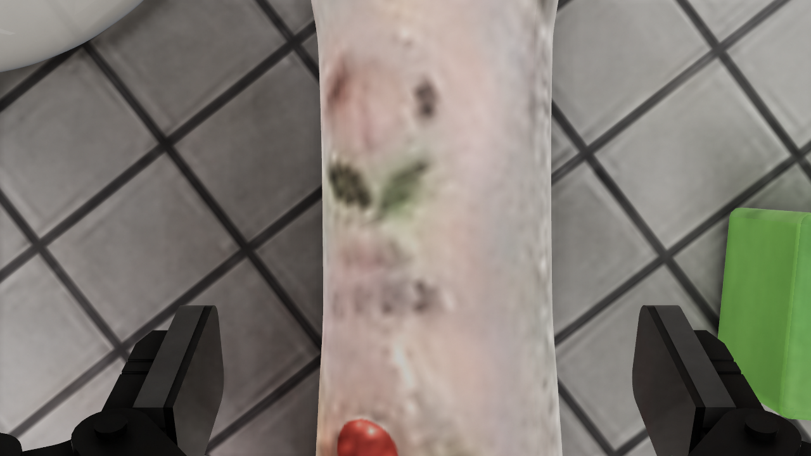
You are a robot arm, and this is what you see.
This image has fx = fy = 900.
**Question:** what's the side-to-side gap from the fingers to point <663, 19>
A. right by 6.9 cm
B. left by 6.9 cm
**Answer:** A

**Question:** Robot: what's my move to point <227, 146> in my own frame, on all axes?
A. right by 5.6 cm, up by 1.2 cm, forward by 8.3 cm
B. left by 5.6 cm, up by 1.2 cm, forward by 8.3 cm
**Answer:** B

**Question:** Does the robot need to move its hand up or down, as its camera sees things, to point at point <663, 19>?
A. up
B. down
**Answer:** A

